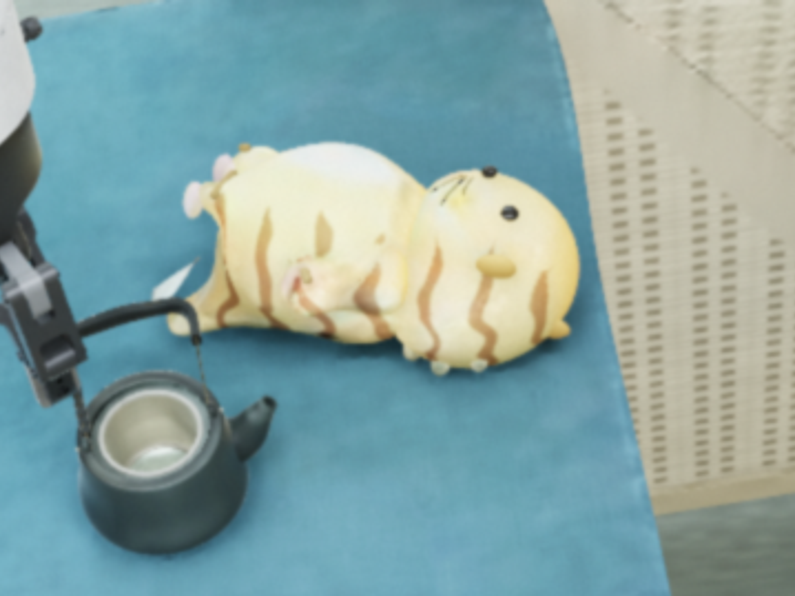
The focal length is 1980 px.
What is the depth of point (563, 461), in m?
1.076
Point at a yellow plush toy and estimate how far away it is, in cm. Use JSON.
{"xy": [366, 220], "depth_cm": 106.8}
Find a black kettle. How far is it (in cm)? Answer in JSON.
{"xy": [218, 484], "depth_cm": 105.8}
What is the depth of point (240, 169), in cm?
115.5
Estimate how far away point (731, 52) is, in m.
1.409
